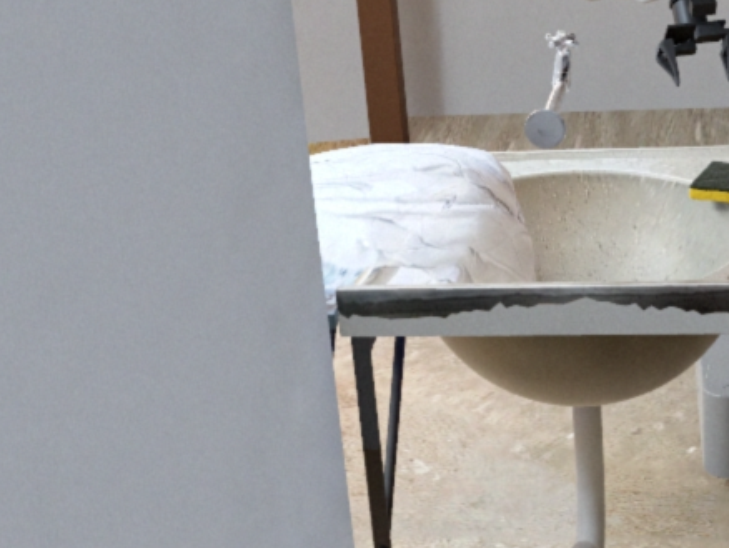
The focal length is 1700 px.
Q: In terms of distance from the camera, does the metal tap located at (x=551, y=130) exceed the point at (x=701, y=37)?
(a) No
(b) Yes
A: (a)
Q: Which one is more distant from the lens: the point at (x=114, y=127) or the point at (x=19, y=147)?
(a) the point at (x=114, y=127)
(b) the point at (x=19, y=147)
A: (a)
Q: Given 100 cm, is the point at (x=302, y=512) nearer the camera than that?
(a) Yes
(b) No
A: (b)
Q: dist the point at (x=277, y=155) to the metal tap located at (x=551, y=130)?
(a) 34 cm
(b) 66 cm
(c) 127 cm
A: (a)
